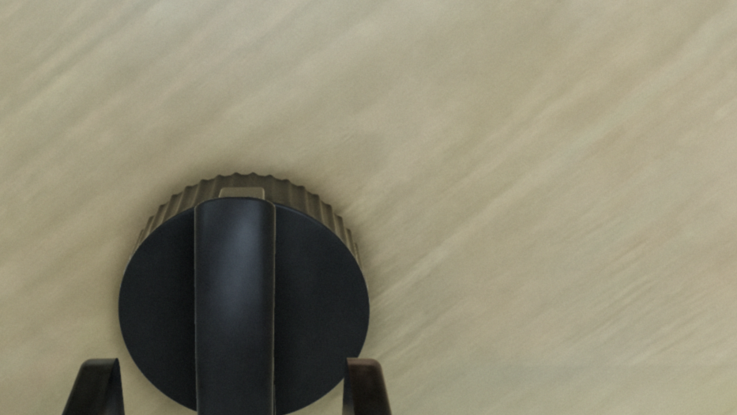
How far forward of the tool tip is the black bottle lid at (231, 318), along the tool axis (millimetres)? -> Around 7 mm forward.
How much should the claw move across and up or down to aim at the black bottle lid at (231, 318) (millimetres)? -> 1 mm to the left and 13 mm up should do it.
